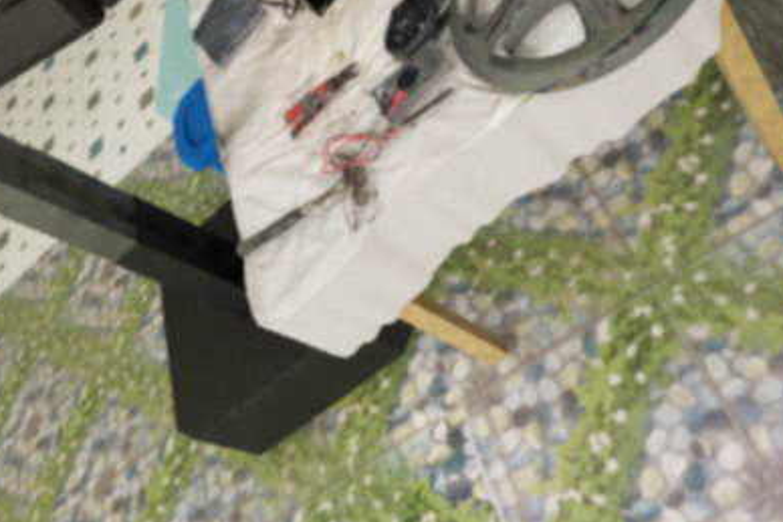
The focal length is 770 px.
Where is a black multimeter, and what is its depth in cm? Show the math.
Location: (406, 81)
Edge pixels: (379, 110), (443, 52)
Span in pixels = √((443 - 379)² + (110 - 52)²) = 86 px
Physical span ≈ 13.1 cm
Distance from the camera = focal length × physical span / span in pixels = 770 × 13.1 / 86 = 117.3 cm
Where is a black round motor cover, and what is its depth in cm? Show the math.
Location: (400, 35)
Edge pixels: (385, 49), (439, 2)
Span in pixels = √((439 - 385)² + (49 - 2)²) = 72 px
Physical span ≈ 11.9 cm
Distance from the camera = focal length × physical span / span in pixels = 770 × 11.9 / 72 = 127.3 cm
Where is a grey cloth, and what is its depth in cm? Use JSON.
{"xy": [220, 27], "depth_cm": 158.4}
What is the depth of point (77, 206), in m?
1.515
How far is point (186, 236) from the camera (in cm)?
175.6
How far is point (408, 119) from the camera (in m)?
1.142
